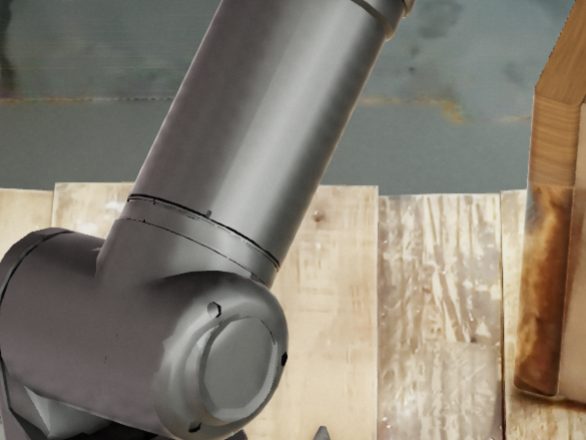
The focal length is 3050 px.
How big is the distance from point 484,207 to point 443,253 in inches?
1.82

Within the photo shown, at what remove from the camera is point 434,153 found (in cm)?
296.1

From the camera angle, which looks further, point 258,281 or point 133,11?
point 133,11

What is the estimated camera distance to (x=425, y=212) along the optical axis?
6.309 feet

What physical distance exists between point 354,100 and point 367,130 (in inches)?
63.79

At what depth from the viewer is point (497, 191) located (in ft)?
9.60

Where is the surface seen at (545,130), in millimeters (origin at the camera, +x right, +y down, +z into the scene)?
(138, -49, 1668)

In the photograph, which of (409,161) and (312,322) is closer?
(312,322)

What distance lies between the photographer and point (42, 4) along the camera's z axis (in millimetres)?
3117

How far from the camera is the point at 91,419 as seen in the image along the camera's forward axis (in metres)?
1.39

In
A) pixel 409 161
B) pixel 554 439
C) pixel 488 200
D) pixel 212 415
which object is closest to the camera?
pixel 212 415

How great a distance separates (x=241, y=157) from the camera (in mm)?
1328

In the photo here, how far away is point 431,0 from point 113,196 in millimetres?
1212

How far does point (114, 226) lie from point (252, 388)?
0.10m

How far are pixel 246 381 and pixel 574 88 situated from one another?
0.41 m

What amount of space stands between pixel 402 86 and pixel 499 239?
3.696 feet

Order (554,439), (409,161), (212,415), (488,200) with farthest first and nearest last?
(409,161), (488,200), (554,439), (212,415)

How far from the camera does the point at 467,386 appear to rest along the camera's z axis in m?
1.83

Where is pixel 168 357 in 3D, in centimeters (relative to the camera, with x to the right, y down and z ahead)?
(-5.2, 5.8, 129.1)

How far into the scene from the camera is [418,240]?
1.91m

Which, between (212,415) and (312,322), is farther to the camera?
(312,322)

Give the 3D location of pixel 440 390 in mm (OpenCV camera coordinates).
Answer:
(88, 102, 1827)

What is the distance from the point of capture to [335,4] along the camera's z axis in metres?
1.35
